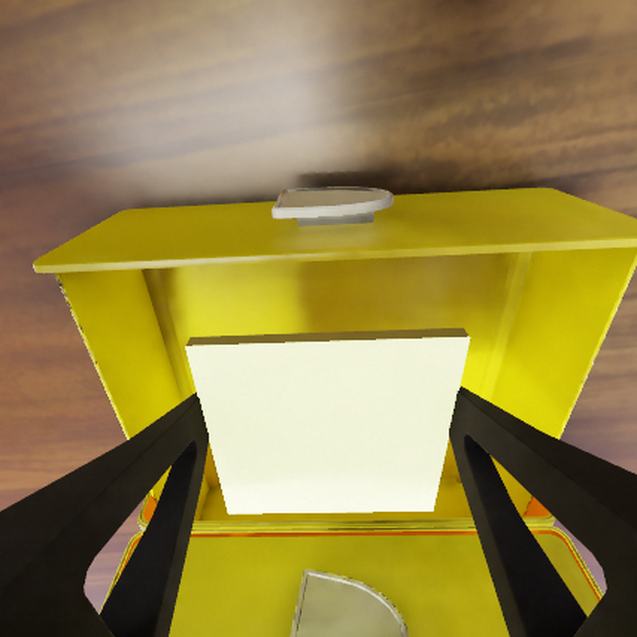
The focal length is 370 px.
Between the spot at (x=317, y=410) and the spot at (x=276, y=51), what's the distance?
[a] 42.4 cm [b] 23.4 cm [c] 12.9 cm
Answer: [c] 12.9 cm
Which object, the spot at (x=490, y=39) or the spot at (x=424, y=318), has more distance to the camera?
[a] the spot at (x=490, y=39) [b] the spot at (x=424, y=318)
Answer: [b] the spot at (x=424, y=318)
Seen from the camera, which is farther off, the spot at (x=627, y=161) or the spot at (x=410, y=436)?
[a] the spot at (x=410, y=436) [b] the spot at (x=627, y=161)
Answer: [b] the spot at (x=627, y=161)
